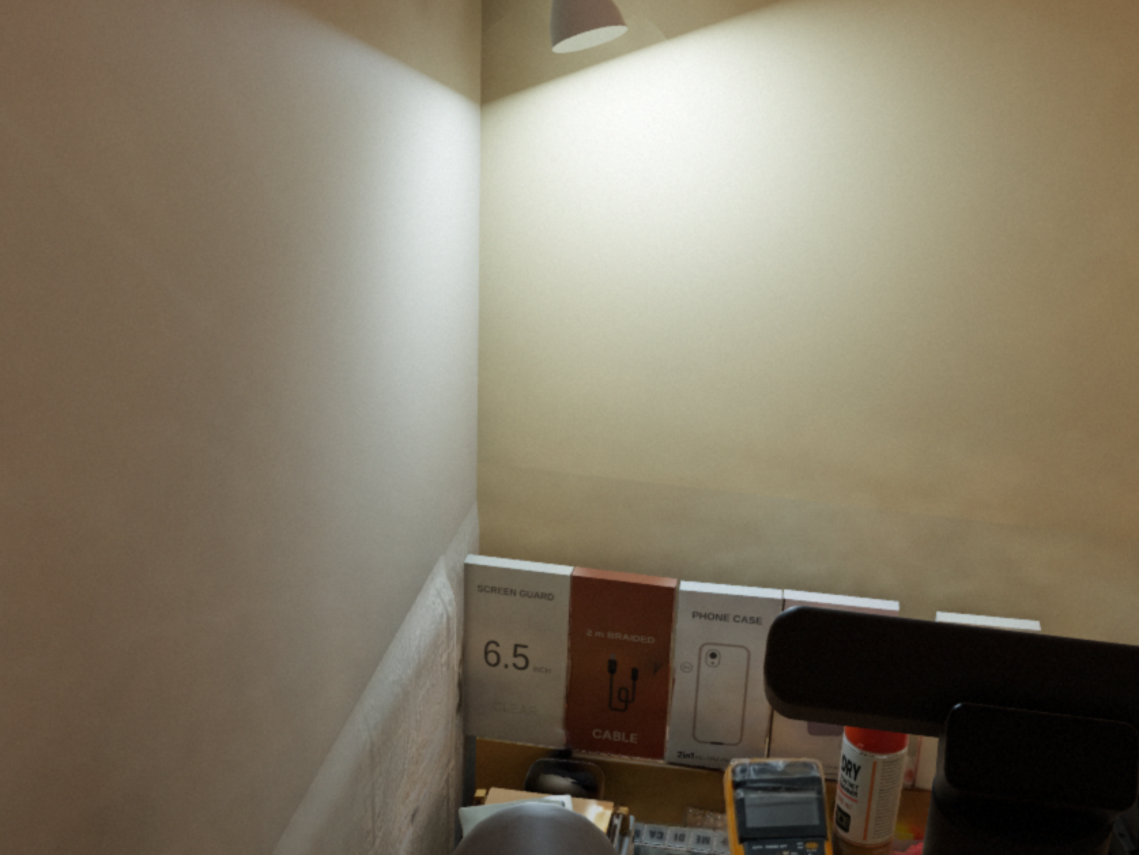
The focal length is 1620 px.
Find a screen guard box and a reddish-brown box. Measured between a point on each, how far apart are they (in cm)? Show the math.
Screen guard box: at (504, 651), depth ≈ 148.5 cm
Reddish-brown box: at (606, 637), depth ≈ 146.5 cm
Offset in the image plane ≈ 9.6 cm
Depth offset = 148.5 - 146.5 = 2.0 cm
Total distance = √(offset in the image plane² + depth offset²) = √(9.6² + 2.0²) = 9.8 cm
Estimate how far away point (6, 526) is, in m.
0.647
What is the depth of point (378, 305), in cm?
111.7
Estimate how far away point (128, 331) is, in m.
0.736
